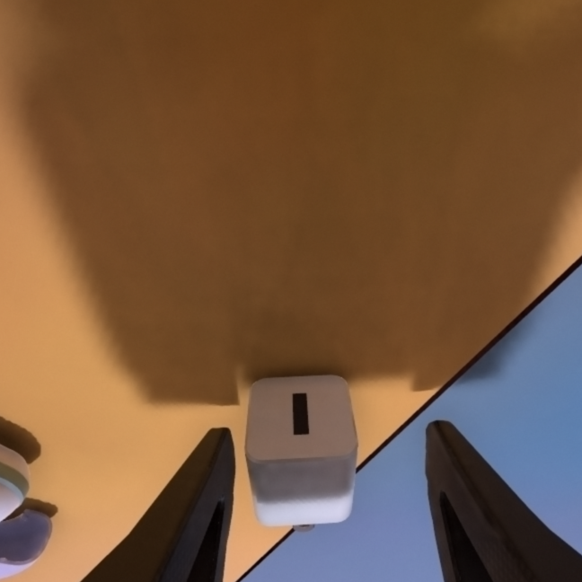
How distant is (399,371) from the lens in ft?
0.349

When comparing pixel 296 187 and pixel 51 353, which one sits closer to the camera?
pixel 296 187

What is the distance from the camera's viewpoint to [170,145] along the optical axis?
73 mm

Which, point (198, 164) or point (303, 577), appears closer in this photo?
point (198, 164)

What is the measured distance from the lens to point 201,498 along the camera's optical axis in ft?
0.240

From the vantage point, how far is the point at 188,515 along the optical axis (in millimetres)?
68

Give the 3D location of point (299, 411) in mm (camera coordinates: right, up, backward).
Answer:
(2, -29, -95)

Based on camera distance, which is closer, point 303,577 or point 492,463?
point 492,463

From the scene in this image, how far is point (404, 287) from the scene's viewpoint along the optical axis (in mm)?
91

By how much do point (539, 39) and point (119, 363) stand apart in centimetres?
11.1

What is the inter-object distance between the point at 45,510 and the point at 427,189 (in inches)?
6.35

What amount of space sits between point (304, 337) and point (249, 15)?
66 millimetres

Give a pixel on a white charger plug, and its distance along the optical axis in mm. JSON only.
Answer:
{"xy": [292, 452], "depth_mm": 86}

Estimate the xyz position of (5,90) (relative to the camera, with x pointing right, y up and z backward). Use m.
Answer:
(-0.047, 0.033, -0.068)

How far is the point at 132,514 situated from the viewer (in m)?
0.143

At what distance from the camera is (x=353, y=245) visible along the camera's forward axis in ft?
0.279

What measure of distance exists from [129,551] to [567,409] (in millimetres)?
124

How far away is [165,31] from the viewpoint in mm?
64
